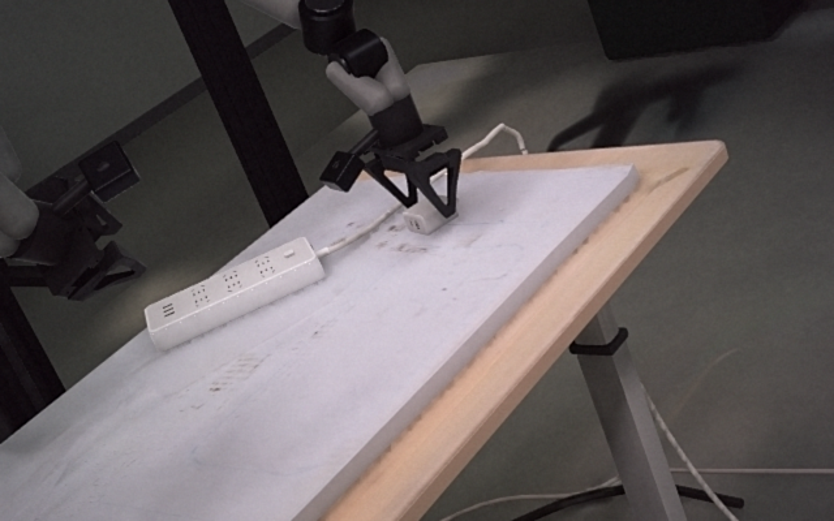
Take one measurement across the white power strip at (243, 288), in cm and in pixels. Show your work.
Real size ≈ 23.4 cm
Endpoints: (148, 332), (328, 250)
Apparent size = √((328 - 148)² + (332 - 250)²) = 198 px
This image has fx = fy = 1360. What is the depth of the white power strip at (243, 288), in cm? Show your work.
Depth = focal length × real size / apparent size = 1360 × 23.4 / 198 = 160.7 cm
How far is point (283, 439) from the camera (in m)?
1.295
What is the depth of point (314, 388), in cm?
136.5
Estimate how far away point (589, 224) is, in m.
1.502
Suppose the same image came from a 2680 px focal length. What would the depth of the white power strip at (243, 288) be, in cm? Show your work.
Depth = focal length × real size / apparent size = 2680 × 23.4 / 198 = 316.7 cm
